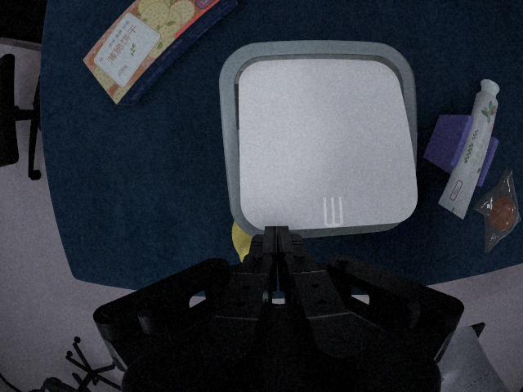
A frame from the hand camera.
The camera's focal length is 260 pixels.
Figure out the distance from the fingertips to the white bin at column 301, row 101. Roughly 9.3 centimeters
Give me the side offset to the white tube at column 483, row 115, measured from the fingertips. Right by 27.4 centimeters
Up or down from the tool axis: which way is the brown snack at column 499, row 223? Down
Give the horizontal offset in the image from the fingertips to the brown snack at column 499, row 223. Right by 40.7 centimeters
